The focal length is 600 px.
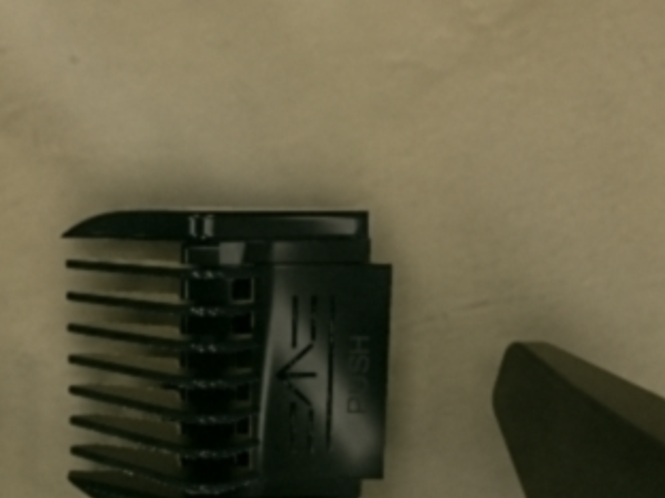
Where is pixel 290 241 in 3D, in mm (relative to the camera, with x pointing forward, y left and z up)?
(85, 6, 1)

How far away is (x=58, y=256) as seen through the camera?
0.088 meters

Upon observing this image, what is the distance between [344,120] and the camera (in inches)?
3.79

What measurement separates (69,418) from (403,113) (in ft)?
0.231

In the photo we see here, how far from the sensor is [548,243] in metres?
0.105

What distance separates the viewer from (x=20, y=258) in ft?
0.283

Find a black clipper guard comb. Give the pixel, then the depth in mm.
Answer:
[307, 394], 86 mm

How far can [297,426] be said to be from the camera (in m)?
0.086

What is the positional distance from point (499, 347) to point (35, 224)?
0.077 m

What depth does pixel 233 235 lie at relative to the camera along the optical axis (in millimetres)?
81

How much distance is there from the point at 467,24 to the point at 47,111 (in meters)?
0.065

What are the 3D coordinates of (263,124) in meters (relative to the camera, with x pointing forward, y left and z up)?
(0.094, 0.011, 0.019)

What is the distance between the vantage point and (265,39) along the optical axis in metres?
0.093

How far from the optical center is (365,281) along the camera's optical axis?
0.287 feet
